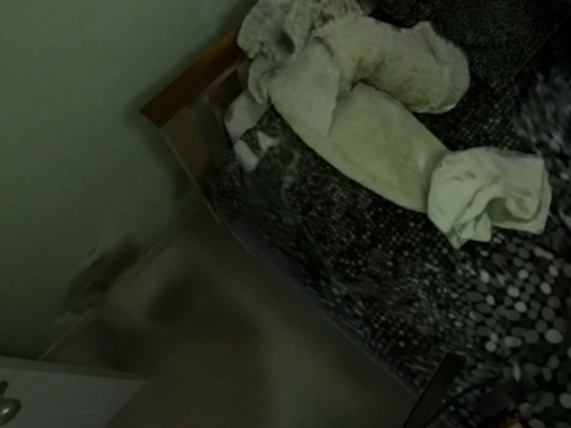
The white crumpled cloth at (484, 184): how wide? -> about 18 cm
Actual length of the white crumpled cloth at (484, 184), please. -> about 26 cm
Work out how far the cream crumpled cloth at (365, 81) is from the camera's viewpoint. -> about 129 cm
